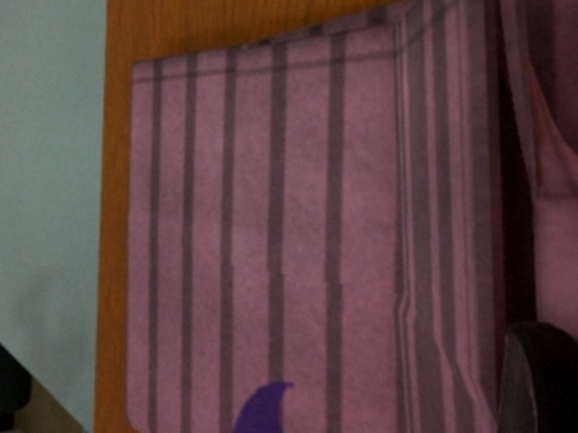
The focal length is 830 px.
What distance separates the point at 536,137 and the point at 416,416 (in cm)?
8.2

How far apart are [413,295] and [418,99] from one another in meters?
0.043

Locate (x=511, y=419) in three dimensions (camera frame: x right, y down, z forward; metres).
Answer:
(0.029, 0.027, 0.111)

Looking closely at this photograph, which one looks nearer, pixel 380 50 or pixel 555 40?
pixel 555 40

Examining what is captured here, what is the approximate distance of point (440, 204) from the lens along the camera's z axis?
5.87 inches

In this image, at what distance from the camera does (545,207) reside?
0.393ft

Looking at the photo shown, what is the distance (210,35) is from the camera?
0.298m

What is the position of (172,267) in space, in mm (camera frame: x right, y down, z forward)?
(-40, 18, 287)

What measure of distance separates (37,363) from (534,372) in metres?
0.704

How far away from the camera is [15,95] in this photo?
0.790m

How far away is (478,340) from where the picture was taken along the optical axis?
0.413ft

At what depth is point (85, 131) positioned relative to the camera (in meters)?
0.649

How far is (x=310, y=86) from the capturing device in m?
0.222

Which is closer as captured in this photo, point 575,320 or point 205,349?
point 575,320

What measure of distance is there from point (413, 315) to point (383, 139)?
45 mm

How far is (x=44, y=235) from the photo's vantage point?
2.384ft

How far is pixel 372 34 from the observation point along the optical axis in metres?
0.202

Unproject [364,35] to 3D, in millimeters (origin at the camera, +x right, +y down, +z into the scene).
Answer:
(19, -45, 205)

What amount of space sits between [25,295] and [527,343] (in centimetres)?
72.1

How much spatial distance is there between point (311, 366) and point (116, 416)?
0.174 metres

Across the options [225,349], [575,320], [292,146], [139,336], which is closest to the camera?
[575,320]

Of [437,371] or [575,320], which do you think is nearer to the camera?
[575,320]

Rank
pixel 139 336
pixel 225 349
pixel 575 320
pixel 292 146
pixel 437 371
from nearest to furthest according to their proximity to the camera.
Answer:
pixel 575 320
pixel 437 371
pixel 292 146
pixel 225 349
pixel 139 336
